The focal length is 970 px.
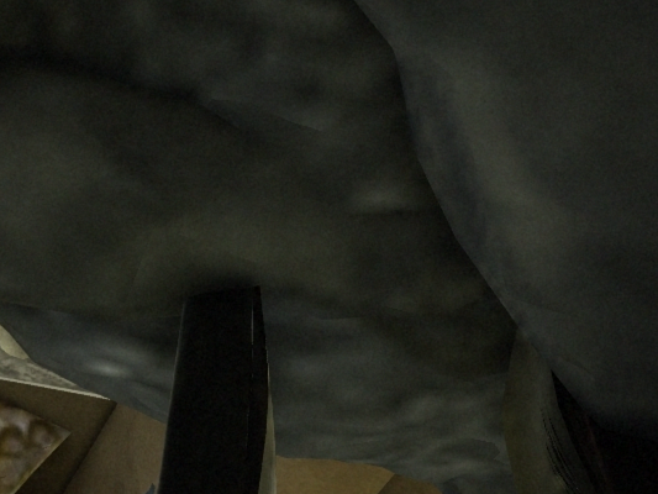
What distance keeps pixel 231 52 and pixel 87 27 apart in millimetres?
11

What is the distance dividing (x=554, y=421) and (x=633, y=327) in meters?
0.019

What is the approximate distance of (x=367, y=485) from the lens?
86.5cm

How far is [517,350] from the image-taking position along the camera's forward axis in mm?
100

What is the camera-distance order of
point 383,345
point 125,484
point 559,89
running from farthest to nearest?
point 125,484 > point 383,345 > point 559,89

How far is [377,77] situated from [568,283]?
22mm

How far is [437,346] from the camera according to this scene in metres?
0.101

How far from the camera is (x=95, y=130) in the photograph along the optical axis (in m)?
0.075

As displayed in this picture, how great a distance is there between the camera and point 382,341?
0.101 metres

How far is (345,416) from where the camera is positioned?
0.108 metres

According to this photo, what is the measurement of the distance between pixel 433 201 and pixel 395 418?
1.29 inches

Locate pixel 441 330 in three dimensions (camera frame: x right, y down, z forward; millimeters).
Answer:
(11, 8, 99)

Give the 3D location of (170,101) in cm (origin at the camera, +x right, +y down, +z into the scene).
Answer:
(-1.3, -1.2, 7.7)

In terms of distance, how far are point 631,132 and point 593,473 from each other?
0.032 meters

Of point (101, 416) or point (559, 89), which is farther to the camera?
point (101, 416)

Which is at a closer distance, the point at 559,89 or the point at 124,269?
the point at 559,89

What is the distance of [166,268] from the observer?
3.31 inches

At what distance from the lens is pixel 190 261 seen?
3.33 inches

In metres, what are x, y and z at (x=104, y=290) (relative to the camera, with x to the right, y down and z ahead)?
(-0.020, 0.004, 0.084)

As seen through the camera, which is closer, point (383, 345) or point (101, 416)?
point (383, 345)

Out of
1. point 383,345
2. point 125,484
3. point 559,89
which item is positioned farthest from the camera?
point 125,484

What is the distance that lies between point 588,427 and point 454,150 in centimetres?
3.0

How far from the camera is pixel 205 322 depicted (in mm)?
85
